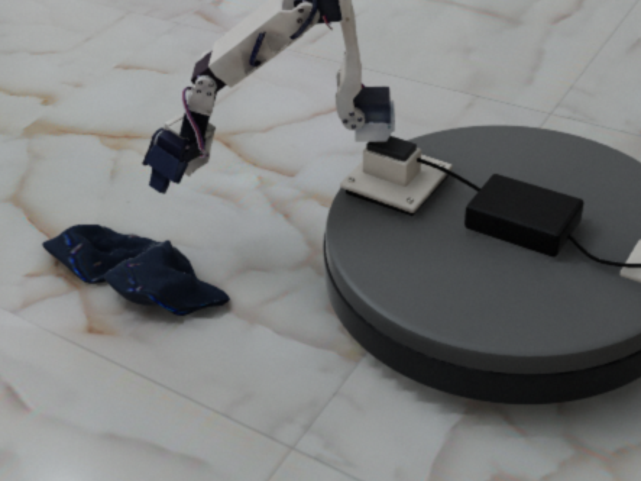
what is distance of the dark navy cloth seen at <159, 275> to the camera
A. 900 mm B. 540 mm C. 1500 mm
A
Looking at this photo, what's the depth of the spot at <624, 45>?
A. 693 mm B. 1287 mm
B
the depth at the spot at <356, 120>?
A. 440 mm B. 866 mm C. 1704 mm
B
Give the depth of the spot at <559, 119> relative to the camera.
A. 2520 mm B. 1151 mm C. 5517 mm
B
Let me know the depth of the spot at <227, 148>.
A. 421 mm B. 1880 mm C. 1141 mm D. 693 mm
C
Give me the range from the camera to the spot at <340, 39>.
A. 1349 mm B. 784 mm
A
